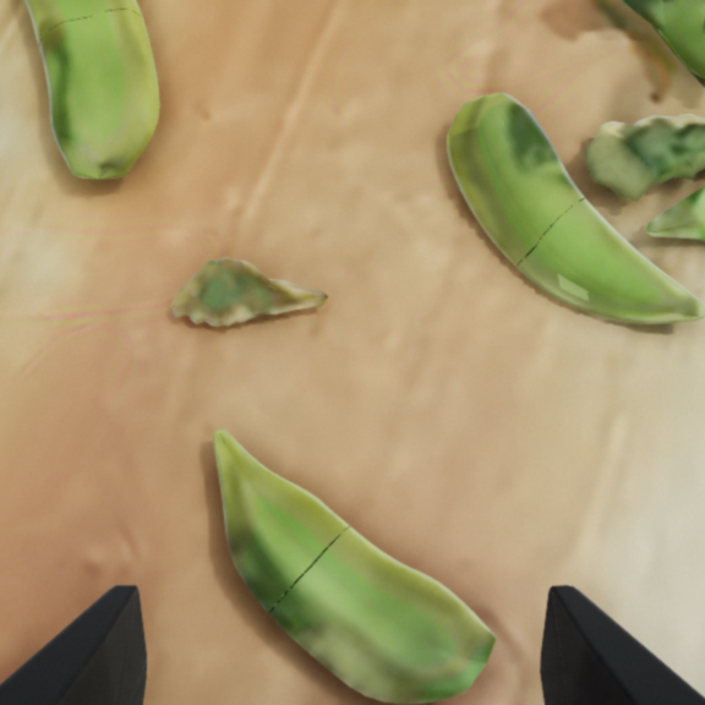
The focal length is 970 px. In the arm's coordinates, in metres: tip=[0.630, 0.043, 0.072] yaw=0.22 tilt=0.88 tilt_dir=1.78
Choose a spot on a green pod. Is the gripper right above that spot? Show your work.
Green pod: pixel (338, 613)
Spot straight below the gripper: (341, 642)
Gap right in the image ≈ 0.000 m
Gap up in the image ≈ 0.003 m
Image right, in the arm's axes = (cos(yaw), sin(yaw)) = (cos(0.22), sin(0.22)) = (0.976, 0.218)
Image up, in the arm's axes = (-sin(yaw), cos(yaw)) = (-0.218, 0.976)
Move = gap right × image right + gap up × image up = 0.000 × (0.976, 0.218) + 0.003 × (-0.218, 0.976) = (-0.001, 0.003) m
New position = tip + move = (0.630, 0.043) + (-0.001, 0.003) = (0.629, 0.046) m
Distance to move = √((-0.001)² + 0.003²) = 0.003 m
Lined up (within 0.02 m)? 0.003 < 0.02, so yes
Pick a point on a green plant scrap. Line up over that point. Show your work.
Green plant scrap: pixel (613, 151)
Spot straight below the gripper: (341, 642)
Gap right in the image ≈ 0.050 m
Gap up in the image ≈ 0.085 m
Image right, in the arm's axes = (cos(yaw), sin(yaw)) = (cos(0.22), sin(0.22)) = (0.976, 0.218)
Image up, in the arm's axes = (-sin(yaw), cos(yaw)) = (-0.218, 0.976)
Move = gap right × image right + gap up × image up = 0.050 × (0.976, 0.218) + 0.085 × (-0.218, 0.976) = (0.030, 0.094) m
New position = tip + move = (0.630, 0.043) + (0.030, 0.094) = (0.660, 0.137) m
Distance to move = √(0.030² + 0.094²) = 0.099 m
Lined up before the move (within 0.02 m)? 0.099 ≥ 0.02, so no
